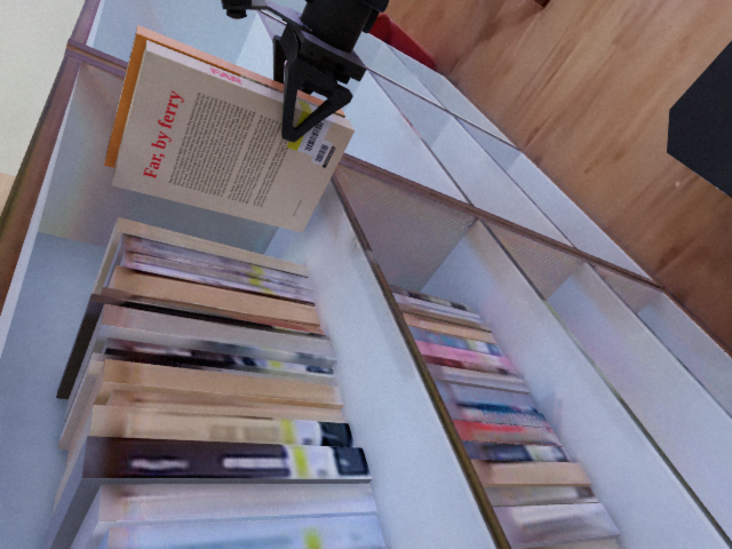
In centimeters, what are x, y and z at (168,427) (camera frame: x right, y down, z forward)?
(-14.3, 11.1, 36.5)

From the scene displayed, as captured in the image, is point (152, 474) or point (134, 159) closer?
point (152, 474)

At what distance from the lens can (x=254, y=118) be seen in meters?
0.49

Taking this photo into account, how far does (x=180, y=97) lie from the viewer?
46.0 cm

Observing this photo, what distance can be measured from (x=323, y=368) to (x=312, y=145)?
0.23 m

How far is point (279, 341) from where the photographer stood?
0.48m

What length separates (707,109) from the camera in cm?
89.9

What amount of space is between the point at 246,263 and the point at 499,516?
1.154ft

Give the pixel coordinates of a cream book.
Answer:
(180, 148)

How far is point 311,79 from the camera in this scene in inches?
18.11

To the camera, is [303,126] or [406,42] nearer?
[303,126]

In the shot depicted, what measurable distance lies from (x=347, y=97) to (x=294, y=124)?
0.06 metres

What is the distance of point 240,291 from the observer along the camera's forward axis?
1.709ft

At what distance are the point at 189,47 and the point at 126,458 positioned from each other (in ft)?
1.20

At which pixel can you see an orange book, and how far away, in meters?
[126, 100], 0.474 meters

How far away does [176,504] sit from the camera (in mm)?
324

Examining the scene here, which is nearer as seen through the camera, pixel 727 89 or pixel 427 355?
pixel 427 355

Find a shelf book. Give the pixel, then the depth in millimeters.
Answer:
(138, 499), 315 millimeters

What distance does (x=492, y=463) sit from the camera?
0.49 m

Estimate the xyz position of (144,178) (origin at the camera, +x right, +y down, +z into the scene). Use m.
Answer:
(-0.220, -0.095, 0.502)
